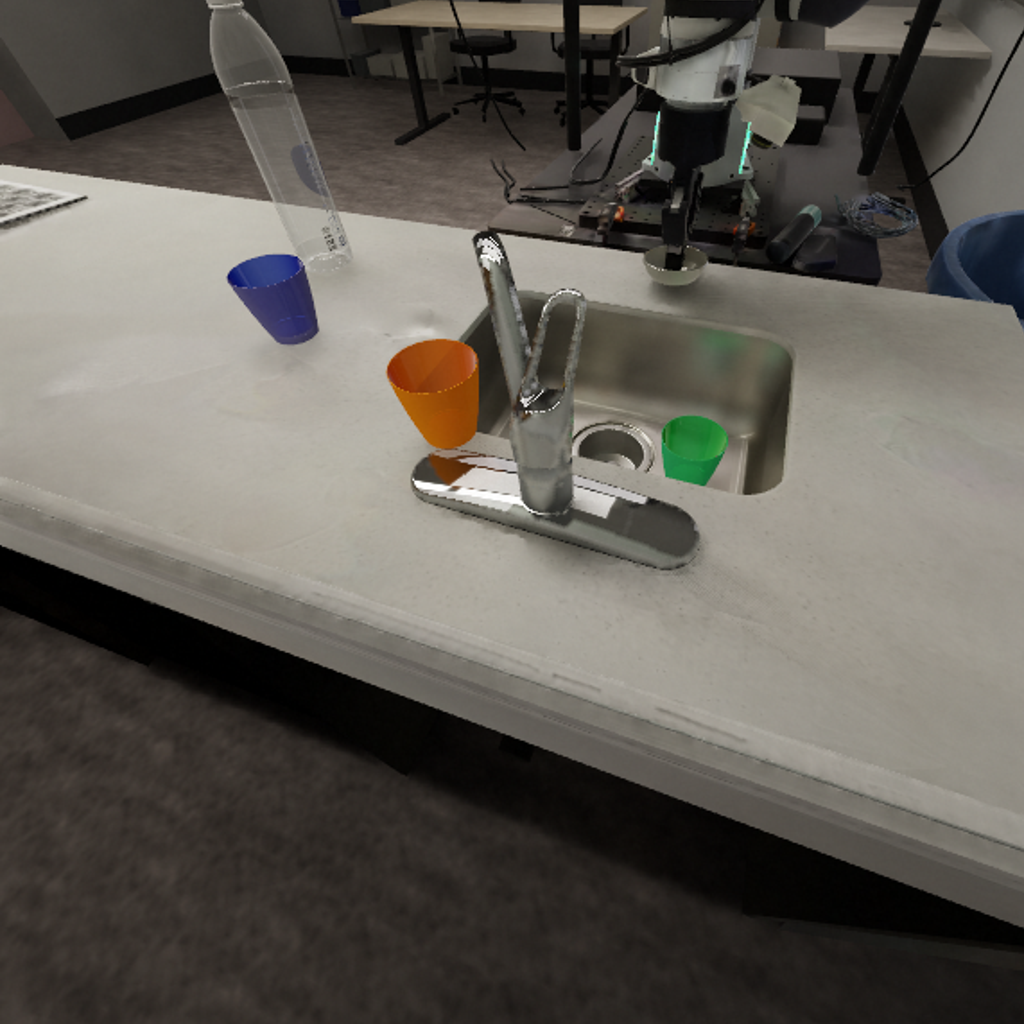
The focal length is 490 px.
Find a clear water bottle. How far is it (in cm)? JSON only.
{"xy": [284, 176], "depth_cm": 59.4}
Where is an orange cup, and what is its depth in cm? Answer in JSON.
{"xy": [424, 382], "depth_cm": 46.7}
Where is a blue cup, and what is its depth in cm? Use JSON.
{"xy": [287, 298], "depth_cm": 53.1}
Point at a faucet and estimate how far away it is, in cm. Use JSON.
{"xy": [538, 499], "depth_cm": 37.9}
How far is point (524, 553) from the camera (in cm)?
39.1
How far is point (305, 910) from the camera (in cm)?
91.6
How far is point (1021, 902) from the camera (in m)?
0.214
